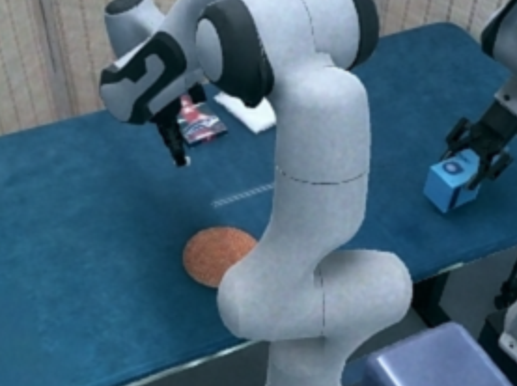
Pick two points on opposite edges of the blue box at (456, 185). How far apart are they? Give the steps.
True span ≈ 9.8 cm
Endpoints: (444, 161), (466, 203)
Span in pixels = sqrt((466 - 444)^2 + (203 - 161)^2) = 47 px
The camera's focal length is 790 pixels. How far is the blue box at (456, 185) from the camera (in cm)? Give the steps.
Depth = focal length * true span / span in pixels = 790 * 9.8 / 47 = 164.7 cm
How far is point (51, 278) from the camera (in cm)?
147.4
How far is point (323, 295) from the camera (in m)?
0.988
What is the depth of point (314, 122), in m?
0.843
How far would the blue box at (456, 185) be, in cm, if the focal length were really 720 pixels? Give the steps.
Depth = focal length * true span / span in pixels = 720 * 9.8 / 47 = 150.1 cm
